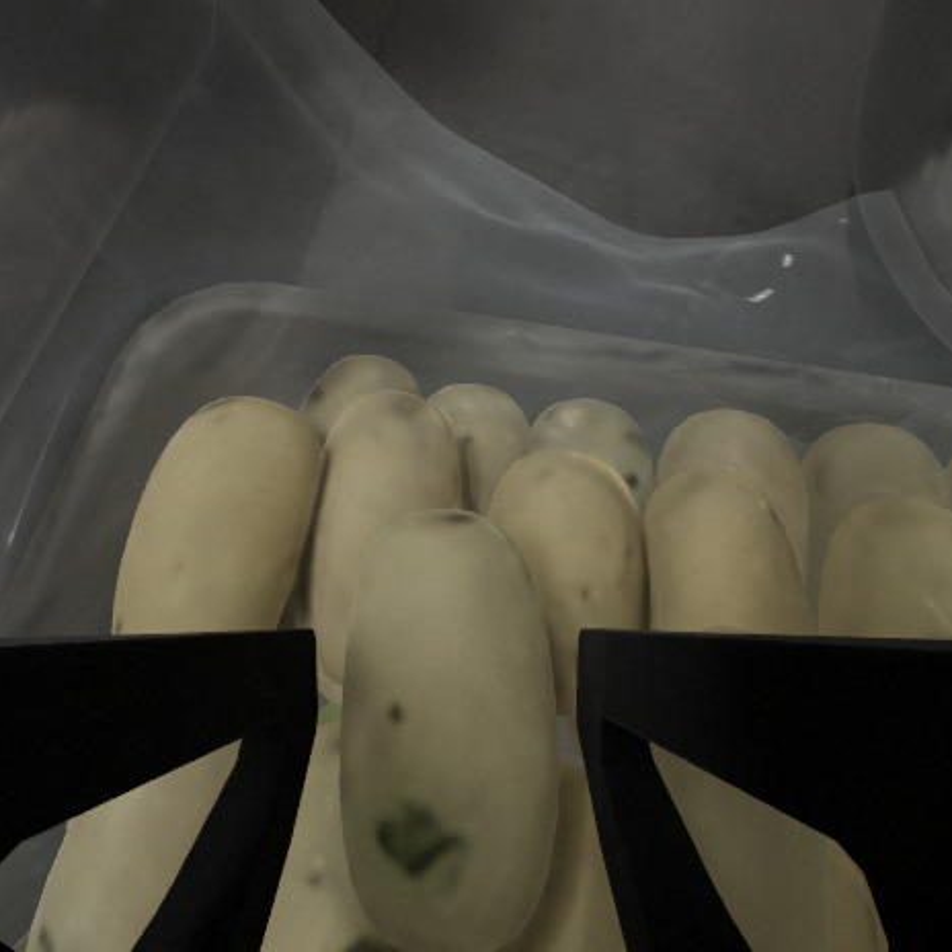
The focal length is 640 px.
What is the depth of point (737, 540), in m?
0.115
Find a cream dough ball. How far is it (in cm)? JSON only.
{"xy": [425, 770], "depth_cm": 7.8}
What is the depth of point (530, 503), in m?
0.117
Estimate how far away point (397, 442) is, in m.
0.126
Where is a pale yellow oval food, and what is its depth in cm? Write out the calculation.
Pixel: (216, 554)
Opposite edges: (139, 504), (303, 543)
Size in the image = √((303 − 139)² + (543 − 504)²) = 169 px
Actual size ≈ 3.1 cm
Distance from the camera = focal length × actual size / size in the image = 640 × 3.1 / 169 = 11.7 cm
